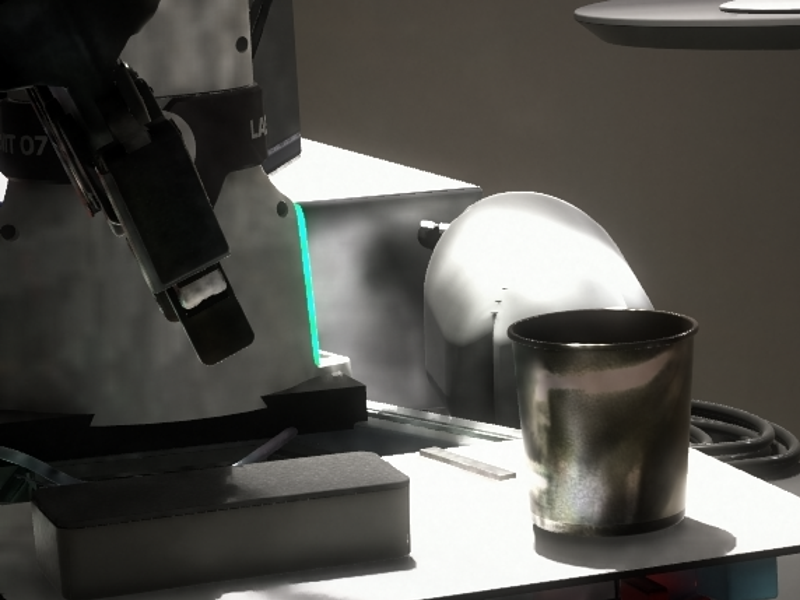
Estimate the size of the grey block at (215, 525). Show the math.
True size ~ 13.0 cm
Opposite edges: (36, 547), (409, 502)
Size in pixels = sqrt((409 - 36)**2 + (547 - 502)**2) = 376 px
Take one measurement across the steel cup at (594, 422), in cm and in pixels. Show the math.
True size ~ 6.1 cm
Opposite edges: (520, 422), (690, 422)
Size in pixels = 690 - 520 = 170 px
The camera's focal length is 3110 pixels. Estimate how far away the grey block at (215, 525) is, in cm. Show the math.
Distance from the camera = focal length * true size / size in pixels = 3110 * 13.0 / 376 = 107.5 cm
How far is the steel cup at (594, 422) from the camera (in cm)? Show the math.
Distance from the camera = focal length * true size / size in pixels = 3110 * 6.1 / 170 = 111.6 cm
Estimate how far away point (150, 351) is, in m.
1.351
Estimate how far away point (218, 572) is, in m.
1.071
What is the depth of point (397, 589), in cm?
105.7
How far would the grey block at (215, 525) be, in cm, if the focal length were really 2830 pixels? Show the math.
Distance from the camera = focal length * true size / size in pixels = 2830 * 13.0 / 376 = 97.8 cm
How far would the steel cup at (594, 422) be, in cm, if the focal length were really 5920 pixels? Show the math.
Distance from the camera = focal length * true size / size in pixels = 5920 * 6.1 / 170 = 212.4 cm
